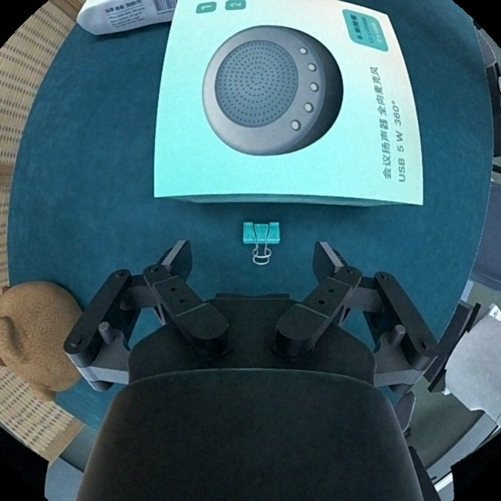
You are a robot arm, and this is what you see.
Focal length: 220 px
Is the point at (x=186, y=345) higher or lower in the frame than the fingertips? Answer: The point at (x=186, y=345) is lower in the frame.
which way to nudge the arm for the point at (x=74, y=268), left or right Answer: Left, as far as I can tell.
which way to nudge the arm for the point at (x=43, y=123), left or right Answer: Left, as far as I can tell.
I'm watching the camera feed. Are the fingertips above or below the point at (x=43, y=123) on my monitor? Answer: The fingertips appear below the point at (x=43, y=123) in the picture.
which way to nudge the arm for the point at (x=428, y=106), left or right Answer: Right, as far as I can tell.
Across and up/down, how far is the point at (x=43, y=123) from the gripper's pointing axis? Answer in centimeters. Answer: Shift 30.0 cm left and 15.5 cm up.
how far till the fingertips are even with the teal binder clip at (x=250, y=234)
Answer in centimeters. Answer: Around 3.9 cm to go.
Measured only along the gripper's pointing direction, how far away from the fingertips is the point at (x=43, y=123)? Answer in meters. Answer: I'd say 0.095 m.
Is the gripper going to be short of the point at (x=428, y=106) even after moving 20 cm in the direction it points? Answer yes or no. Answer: No
